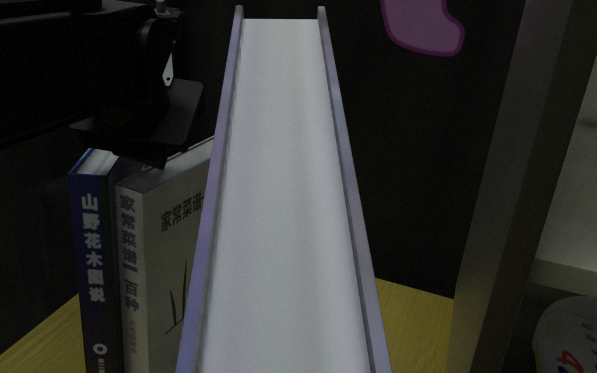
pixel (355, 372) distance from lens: 8.8cm
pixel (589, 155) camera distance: 48.4cm
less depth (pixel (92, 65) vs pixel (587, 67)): Pixel (587, 67)
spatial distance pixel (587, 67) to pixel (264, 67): 16.8cm
